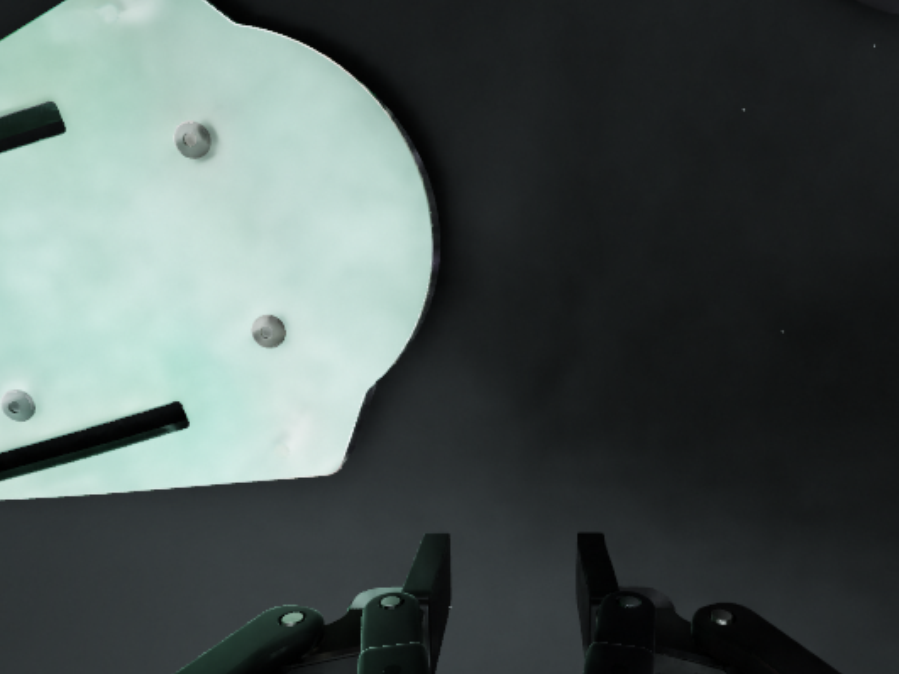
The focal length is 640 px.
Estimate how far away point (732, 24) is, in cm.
23.5
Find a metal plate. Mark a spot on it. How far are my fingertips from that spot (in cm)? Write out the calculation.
Where the fingertips would meet: pixel (514, 566), depth ≈ 18.2 cm
Metal plate: pixel (141, 246), depth ≈ 23.0 cm
Forward = object depth − fingertip depth = 23.0 − 18.2 = 4.8 cm
Right of the fingertips ≈ -13.5 cm
Down from the fingertips ≈ -9.9 cm
Straight-line distance = √(forward² + right² + down²) = √(4.8² + (-13.5)² + (-9.9)²) = 17.4 cm
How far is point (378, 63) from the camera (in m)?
0.237
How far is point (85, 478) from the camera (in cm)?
24.9
